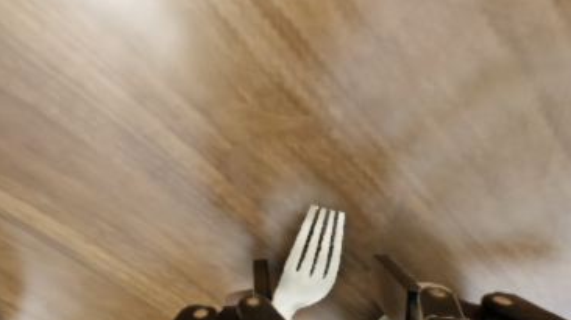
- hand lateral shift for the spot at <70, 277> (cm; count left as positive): +13.0
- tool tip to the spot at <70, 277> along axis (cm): 0.8
